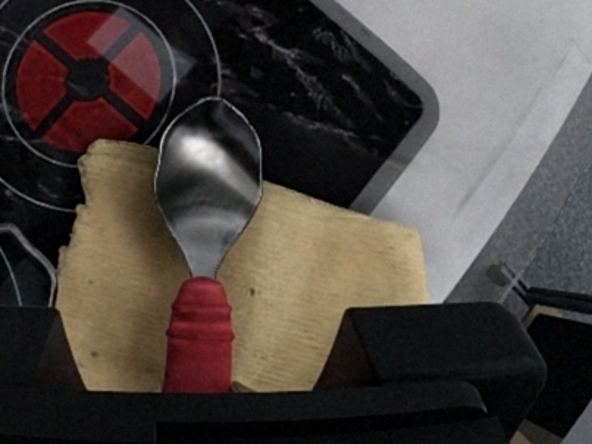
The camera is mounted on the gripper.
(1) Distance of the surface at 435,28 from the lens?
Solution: roughly 0.20 m
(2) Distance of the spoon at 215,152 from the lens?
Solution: roughly 0.16 m
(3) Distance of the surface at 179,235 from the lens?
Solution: roughly 0.16 m
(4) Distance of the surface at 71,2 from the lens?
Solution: roughly 0.17 m
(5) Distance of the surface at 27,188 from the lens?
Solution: roughly 0.17 m
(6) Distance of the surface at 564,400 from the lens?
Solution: roughly 0.64 m
